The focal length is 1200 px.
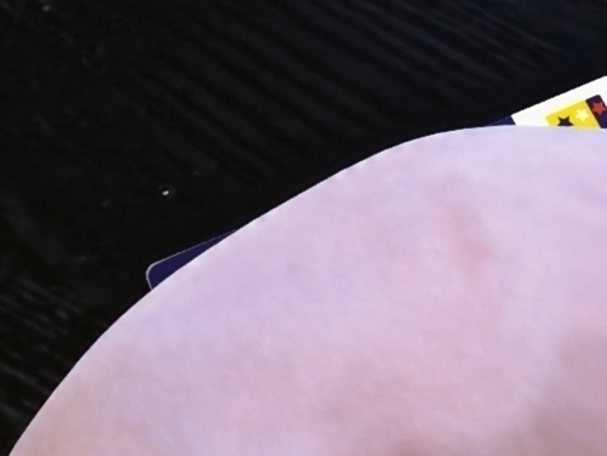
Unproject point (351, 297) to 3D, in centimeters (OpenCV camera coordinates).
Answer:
(0.4, 0.5, 8.9)

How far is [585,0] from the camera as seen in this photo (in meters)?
0.325

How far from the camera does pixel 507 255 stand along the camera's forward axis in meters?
0.088

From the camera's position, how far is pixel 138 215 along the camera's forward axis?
312mm

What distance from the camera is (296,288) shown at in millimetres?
93

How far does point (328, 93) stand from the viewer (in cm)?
32.1

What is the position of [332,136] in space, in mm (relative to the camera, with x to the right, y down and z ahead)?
(8, -24, 316)

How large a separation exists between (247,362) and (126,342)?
0.55 inches

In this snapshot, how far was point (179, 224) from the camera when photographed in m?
0.310

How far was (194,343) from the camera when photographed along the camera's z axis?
0.303 feet

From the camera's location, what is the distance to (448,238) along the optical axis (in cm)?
9.1

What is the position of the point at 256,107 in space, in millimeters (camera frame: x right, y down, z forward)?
(-12, -32, 321)

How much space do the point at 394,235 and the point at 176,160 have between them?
22.8 centimetres

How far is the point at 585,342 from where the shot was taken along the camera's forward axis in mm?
81
